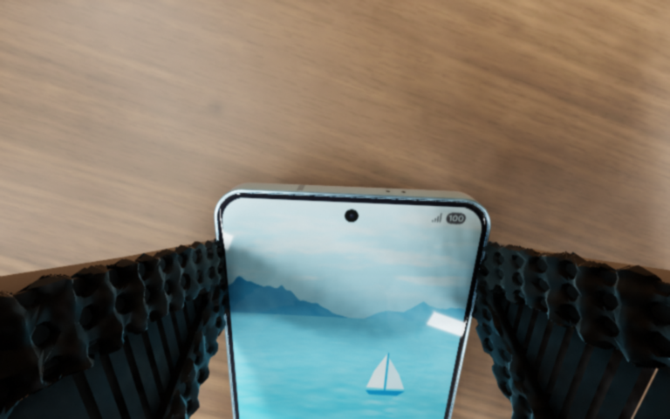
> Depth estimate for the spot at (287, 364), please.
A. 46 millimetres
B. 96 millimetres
B
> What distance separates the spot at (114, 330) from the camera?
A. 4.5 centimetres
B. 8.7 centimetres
A
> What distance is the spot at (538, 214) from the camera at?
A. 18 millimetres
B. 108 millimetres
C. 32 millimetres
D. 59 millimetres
B
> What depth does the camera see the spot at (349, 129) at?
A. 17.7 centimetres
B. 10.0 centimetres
B
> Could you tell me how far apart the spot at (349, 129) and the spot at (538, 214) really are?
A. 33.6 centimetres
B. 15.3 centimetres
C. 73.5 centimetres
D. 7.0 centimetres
D
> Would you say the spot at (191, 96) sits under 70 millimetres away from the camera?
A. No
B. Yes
A
